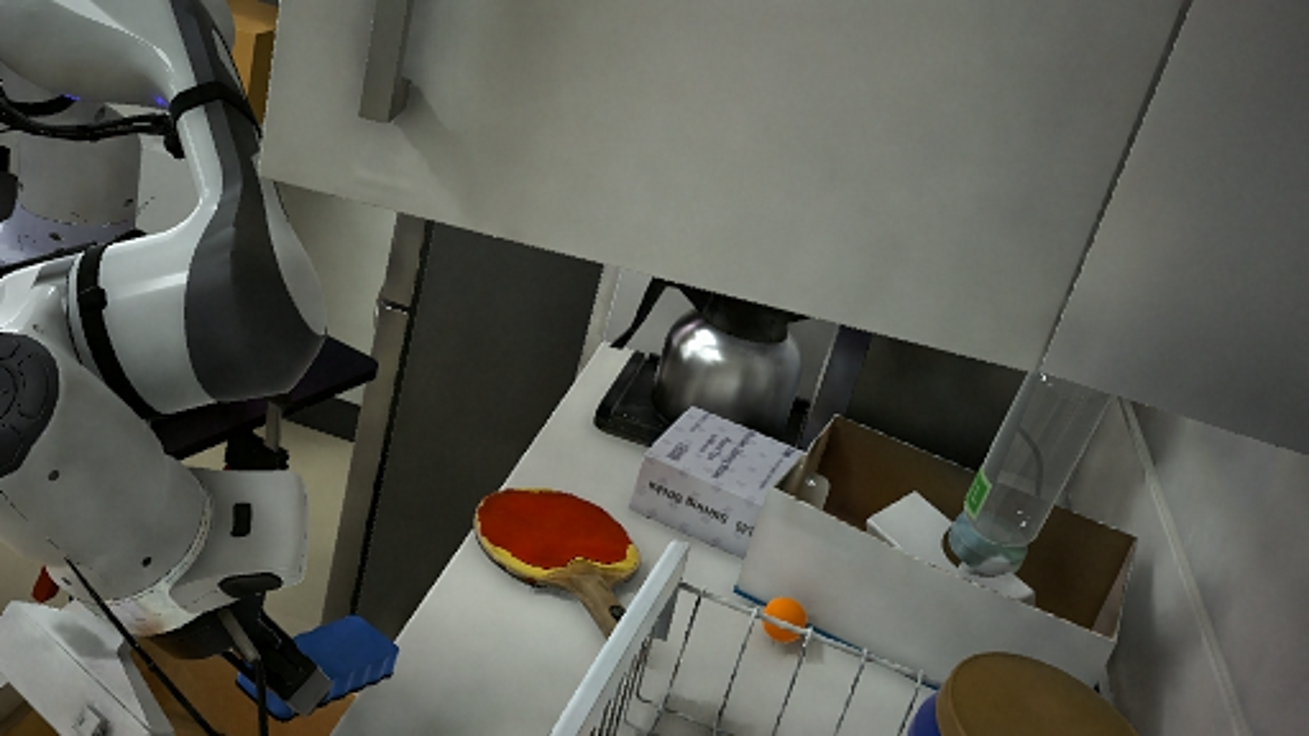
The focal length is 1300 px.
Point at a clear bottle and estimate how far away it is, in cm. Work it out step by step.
Pixel: (1052, 433)
Edges: (986, 457), (1058, 493)
Apparent size = sqrt((1058 - 986)^2 + (493 - 457)^2) = 80 px
Physical size ≈ 6.6 cm
Distance from the camera = focal length * physical size / apparent size = 1300 * 6.6 / 80 = 107.2 cm
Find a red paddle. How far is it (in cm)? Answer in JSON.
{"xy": [589, 558], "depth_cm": 119.0}
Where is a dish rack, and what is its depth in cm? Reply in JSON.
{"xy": [609, 668], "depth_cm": 85.3}
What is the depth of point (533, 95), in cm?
52.4
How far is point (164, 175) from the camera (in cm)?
250.6
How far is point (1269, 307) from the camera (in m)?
0.53
